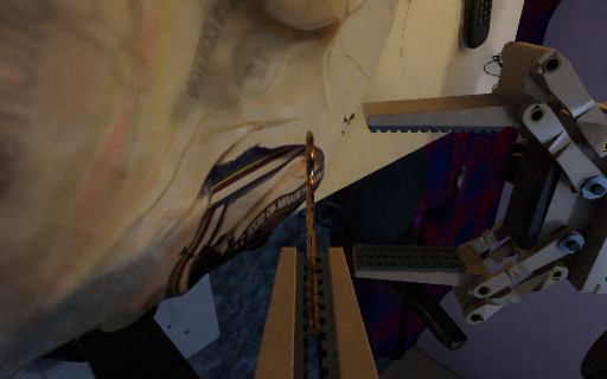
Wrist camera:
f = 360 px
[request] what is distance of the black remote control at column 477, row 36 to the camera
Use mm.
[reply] 511
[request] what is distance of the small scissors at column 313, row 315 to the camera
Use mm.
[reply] 84
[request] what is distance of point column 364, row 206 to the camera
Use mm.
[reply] 1104
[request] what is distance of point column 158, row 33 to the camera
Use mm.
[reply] 211
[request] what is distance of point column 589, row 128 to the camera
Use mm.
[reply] 139
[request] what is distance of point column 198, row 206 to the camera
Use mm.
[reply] 281
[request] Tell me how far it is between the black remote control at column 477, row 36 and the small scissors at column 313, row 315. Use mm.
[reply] 551
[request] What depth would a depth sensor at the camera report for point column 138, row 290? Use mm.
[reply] 273
